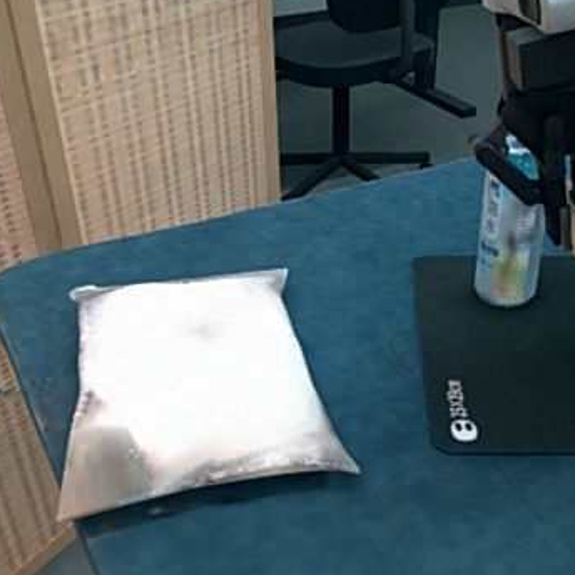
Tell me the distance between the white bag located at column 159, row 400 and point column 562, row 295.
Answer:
15.7 inches
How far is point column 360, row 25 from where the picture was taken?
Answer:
87.1 inches
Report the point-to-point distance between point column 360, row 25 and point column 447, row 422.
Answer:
70.7 inches
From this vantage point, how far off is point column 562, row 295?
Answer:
29.6 inches
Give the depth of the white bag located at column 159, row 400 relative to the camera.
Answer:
22.2 inches
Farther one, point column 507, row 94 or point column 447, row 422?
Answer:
point column 447, row 422
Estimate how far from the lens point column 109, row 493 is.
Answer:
20.5 inches
